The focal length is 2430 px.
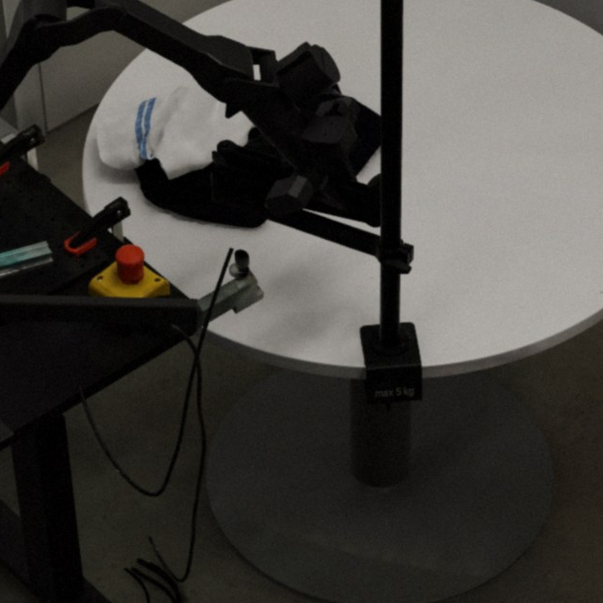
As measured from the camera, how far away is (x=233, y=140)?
138.09 inches

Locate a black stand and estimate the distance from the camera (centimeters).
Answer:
[391, 371], 330.4 centimeters

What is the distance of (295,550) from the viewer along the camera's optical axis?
3988 mm

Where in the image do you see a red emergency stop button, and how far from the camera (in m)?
(134, 257), 3.120 m

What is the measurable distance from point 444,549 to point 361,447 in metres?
0.215

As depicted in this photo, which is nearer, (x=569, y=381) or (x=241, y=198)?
(x=241, y=198)

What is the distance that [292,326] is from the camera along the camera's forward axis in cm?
336.8

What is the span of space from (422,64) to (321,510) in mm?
779

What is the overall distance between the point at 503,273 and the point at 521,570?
2.328 ft

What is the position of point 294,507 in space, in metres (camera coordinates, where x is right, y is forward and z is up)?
(-0.012, 4.053, -0.343)

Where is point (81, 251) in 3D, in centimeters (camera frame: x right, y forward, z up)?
(-29.5, 325.3, 6.7)

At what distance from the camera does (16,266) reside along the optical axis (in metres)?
3.227

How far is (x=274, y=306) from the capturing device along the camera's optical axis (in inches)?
133.76

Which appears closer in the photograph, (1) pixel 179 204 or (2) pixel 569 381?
(1) pixel 179 204

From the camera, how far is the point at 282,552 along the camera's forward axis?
3986 millimetres

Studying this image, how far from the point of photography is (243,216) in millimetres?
3509

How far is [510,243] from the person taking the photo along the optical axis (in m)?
3.484

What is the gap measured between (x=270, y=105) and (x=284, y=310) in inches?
15.16

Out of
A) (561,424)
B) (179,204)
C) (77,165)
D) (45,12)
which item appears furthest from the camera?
(77,165)
